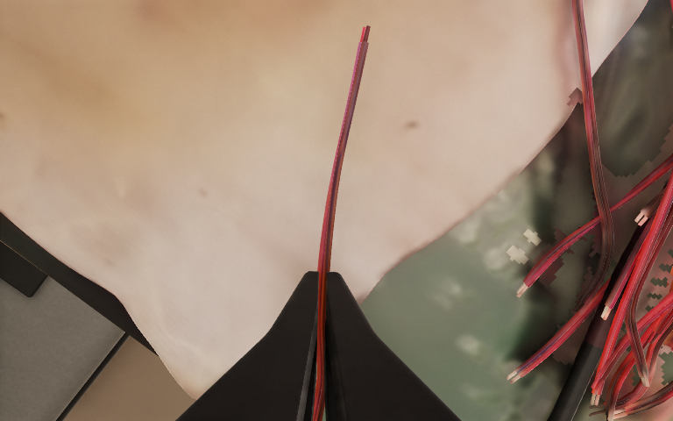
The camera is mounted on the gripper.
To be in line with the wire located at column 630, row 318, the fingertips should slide four inches to the right.
